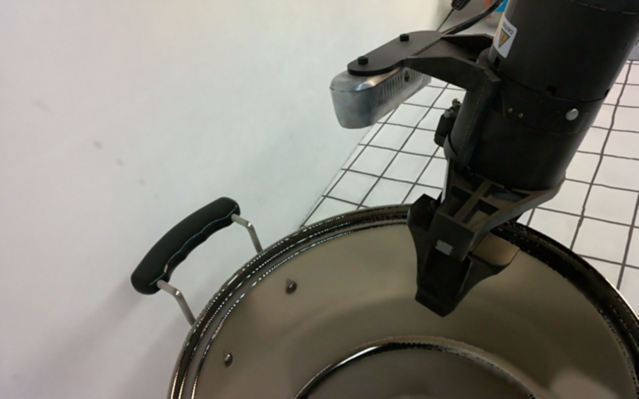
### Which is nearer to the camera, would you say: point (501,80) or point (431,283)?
Point (501,80) is nearer.

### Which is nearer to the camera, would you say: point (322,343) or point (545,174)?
Point (545,174) is nearer.

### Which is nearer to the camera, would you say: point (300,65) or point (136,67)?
Point (136,67) is nearer.

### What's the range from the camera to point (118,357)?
Maybe 361 millimetres.

